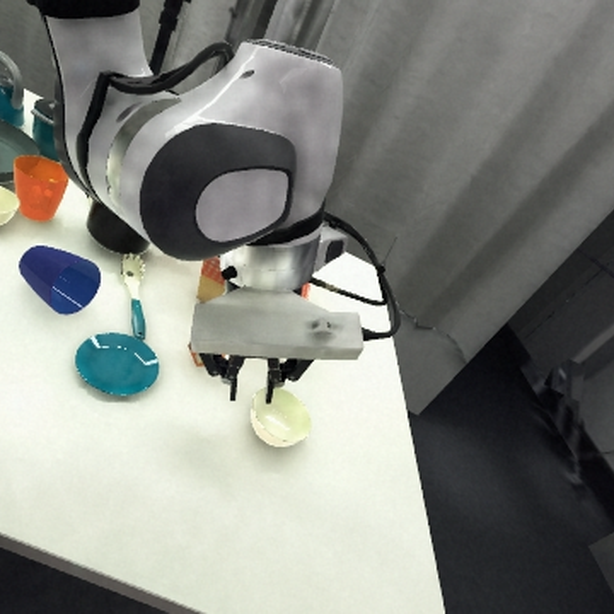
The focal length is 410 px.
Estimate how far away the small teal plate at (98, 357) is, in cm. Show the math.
Physical size ≈ 9.9 cm
Opposite edges: (75, 364), (158, 364)
Size in the image = 158 − 75 = 83 px
Distance = focal length × physical size / size in the image = 410 × 9.9 / 83 = 48.9 cm
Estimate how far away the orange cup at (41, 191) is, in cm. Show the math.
Physical size ≈ 10.3 cm
Opposite edges: (41, 156), (41, 221)
Size in the image = 221 − 156 = 65 px
Distance = focal length × physical size / size in the image = 410 × 10.3 / 65 = 65.0 cm
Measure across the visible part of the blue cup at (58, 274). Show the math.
Physical size ≈ 6.8 cm
Opposite edges: (45, 301), (70, 252)
Size in the image = √((70 − 45)² + (301 − 252)²) = 55 px
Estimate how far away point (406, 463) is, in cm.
59.7
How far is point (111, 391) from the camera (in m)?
0.47
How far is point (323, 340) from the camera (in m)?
0.31
